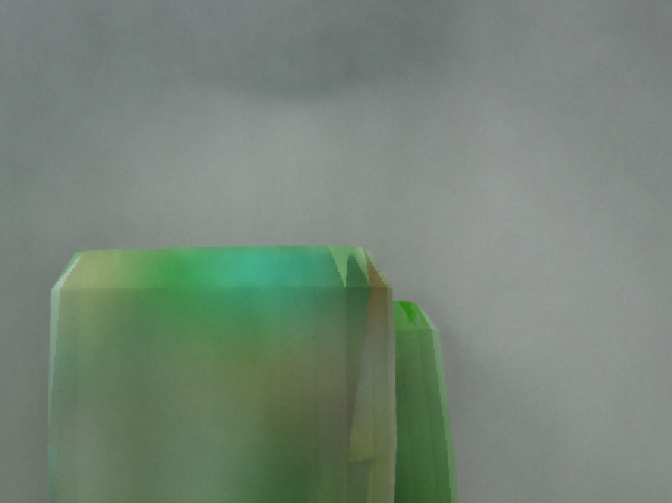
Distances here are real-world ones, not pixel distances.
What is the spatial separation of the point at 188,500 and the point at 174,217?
0.117 m

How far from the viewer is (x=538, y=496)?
26.4 centimetres

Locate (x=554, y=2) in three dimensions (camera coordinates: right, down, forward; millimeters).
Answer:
(62, -72, 214)

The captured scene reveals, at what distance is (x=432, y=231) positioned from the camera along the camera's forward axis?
0.885ft

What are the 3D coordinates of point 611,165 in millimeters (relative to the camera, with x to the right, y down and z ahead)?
(83, -26, 229)

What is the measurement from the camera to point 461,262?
26.8cm

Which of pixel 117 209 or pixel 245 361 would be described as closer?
pixel 245 361

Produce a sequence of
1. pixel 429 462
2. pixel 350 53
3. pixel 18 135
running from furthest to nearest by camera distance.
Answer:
pixel 350 53 > pixel 429 462 > pixel 18 135

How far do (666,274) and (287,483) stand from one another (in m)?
0.133

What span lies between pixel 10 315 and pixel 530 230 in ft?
0.566

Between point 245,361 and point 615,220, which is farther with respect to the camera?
point 615,220

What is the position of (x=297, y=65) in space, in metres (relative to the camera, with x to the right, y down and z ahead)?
(-0.014, -0.066, 0.251)

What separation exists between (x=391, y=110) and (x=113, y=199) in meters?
0.103

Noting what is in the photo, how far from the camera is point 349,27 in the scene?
0.243 m

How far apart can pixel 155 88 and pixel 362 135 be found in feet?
0.251

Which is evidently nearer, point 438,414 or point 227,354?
point 227,354

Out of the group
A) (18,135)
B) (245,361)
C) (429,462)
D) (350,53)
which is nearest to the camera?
(245,361)

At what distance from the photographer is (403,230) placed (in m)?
0.274

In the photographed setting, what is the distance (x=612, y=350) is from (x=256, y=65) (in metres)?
0.150

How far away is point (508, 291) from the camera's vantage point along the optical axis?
261mm

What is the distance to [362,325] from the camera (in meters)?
0.172

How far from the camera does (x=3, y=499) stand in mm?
209

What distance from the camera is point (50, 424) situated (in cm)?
18.0
